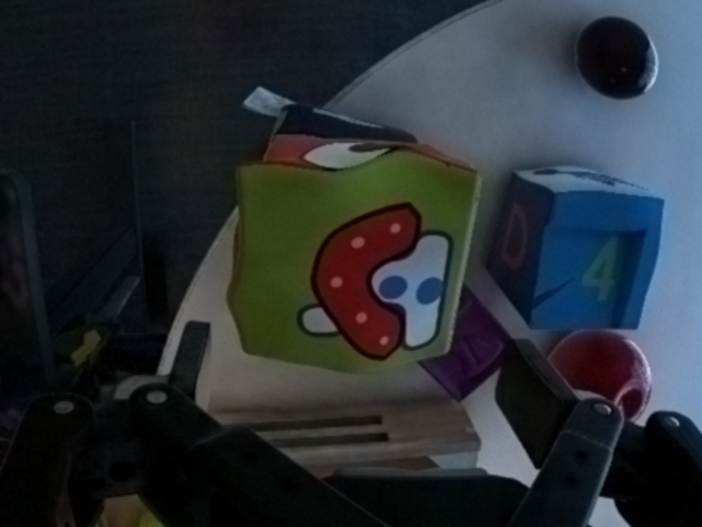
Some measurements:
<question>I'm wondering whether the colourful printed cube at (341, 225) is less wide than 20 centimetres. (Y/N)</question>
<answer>Y</answer>
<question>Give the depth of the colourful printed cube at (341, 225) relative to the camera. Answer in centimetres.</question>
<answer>18.9 centimetres</answer>
